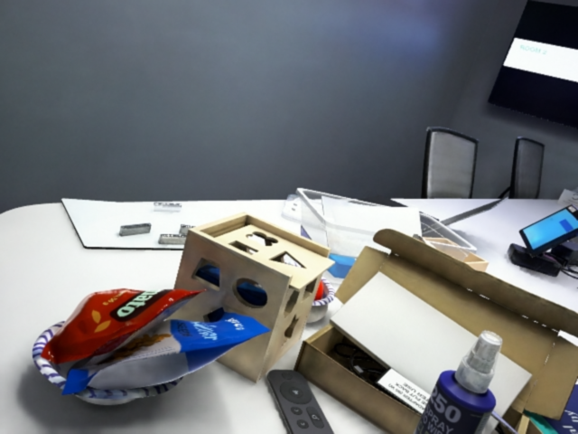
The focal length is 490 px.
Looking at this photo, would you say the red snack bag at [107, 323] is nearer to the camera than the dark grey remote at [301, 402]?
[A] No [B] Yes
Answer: B
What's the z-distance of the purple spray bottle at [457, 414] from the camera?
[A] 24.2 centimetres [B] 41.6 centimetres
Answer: B
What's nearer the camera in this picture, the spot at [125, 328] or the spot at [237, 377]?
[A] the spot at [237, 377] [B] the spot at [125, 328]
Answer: B
